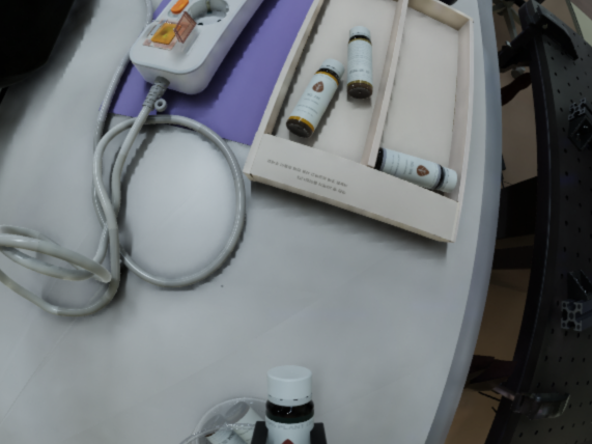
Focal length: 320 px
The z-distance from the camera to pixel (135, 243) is 0.247 m.
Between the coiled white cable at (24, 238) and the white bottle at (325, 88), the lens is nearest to the coiled white cable.
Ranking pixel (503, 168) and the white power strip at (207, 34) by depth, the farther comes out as pixel (503, 168).
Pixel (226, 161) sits 0.266 m from the camera.
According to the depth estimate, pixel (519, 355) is 0.270 m from the camera.
